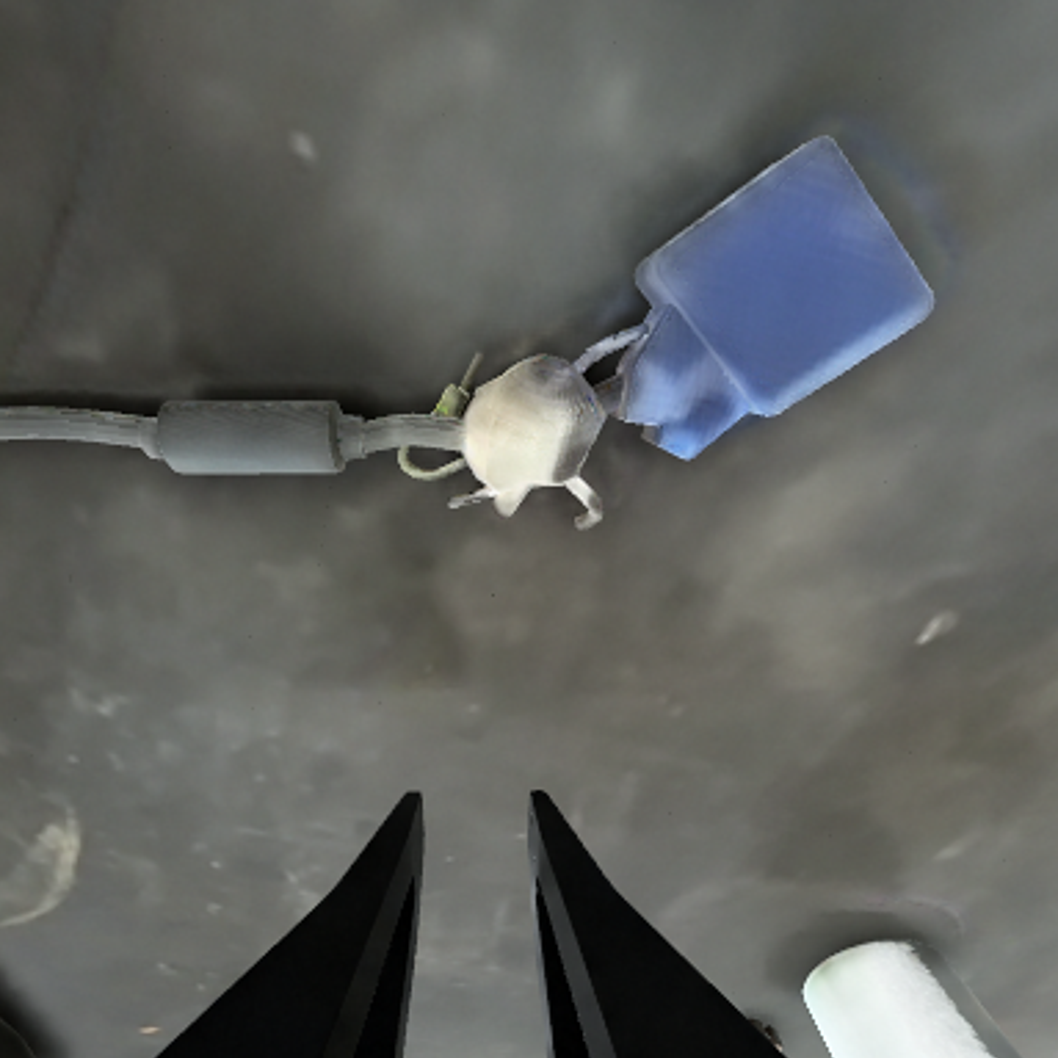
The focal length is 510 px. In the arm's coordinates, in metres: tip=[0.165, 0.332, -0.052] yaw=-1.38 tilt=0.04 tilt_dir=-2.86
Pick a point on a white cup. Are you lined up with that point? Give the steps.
White cup: pixel (890, 1017)
Where the gripper would land: (476, 709)
Gap right in the image ≈ 0.131 m
Gap up in the image ≈ -0.104 m
Image right, in the arm's axes = (cos(yaw), sin(yaw)) = (cos(-1.38), sin(-1.38)) = (0.190, -0.982)
Image up, in the arm's axes = (-sin(yaw), cos(yaw)) = (0.982, 0.190)
Move = gap right · image right + gap up · image up = 0.131 · (0.190, -0.982) + (-0.104) · (0.982, 0.190) = (-0.077, -0.148) m
New position = tip + move = (0.165, 0.332) + (-0.077, -0.148) = (0.088, 0.184) m
Length of the move = √((-0.077)² + (-0.148)²) = 0.167 m
Lined up (within 0.02 m)? 0.167 ≥ 0.02, so no
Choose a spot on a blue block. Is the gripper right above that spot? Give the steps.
Blue block: pixel (794, 316)
Where the gripper would land: (476, 709)
Gap right in the image ≈ 0.051 m
Gap up in the image ≈ 0.090 m
Image right, in the arm's axes = (cos(yaw), sin(yaw)) = (cos(-1.38), sin(-1.38)) = (0.190, -0.982)
Image up, in the arm's axes = (-sin(yaw), cos(yaw)) = (0.982, 0.190)
Move = gap right · image right + gap up · image up = 0.051 · (0.190, -0.982) + 0.090 · (0.982, 0.190) = (0.098, -0.033) m
New position = tip + move = (0.165, 0.332) + (0.098, -0.033) = (0.263, 0.299) m
Length of the move = √(0.098² + (-0.033)²) = 0.103 m
Lined up (within 0.02 m)? 0.103 ≥ 0.02, so no
